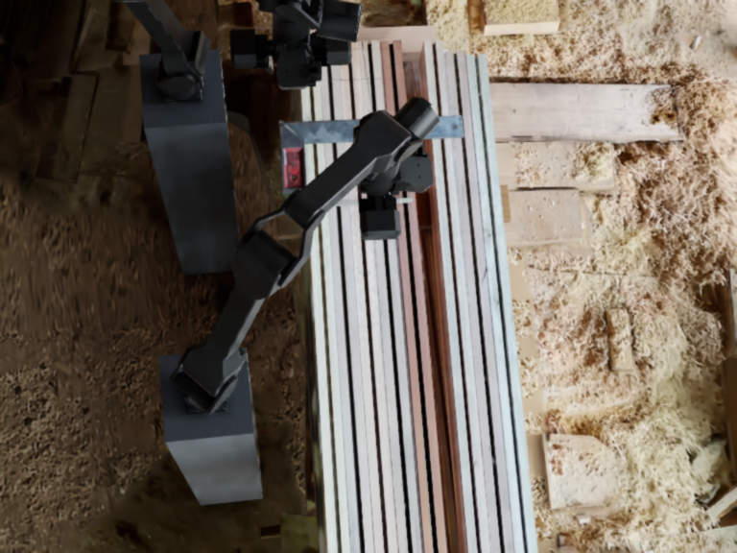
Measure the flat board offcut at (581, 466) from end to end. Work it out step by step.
Physical span ≈ 12.7 cm
Endpoints: (578, 434), (586, 506)
Span in the image = sqrt((586 - 578)^2 + (506 - 434)^2) = 72 px
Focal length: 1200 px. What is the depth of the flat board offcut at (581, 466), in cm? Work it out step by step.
Distance from the camera = focal length * physical span / span in the image = 1200 * 12.7 / 72 = 211.7 cm
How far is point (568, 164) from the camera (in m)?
2.289
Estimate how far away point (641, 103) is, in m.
2.325
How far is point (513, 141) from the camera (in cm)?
230.5
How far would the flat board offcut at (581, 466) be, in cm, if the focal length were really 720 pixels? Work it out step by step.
Distance from the camera = focal length * physical span / span in the image = 720 * 12.7 / 72 = 127.0 cm
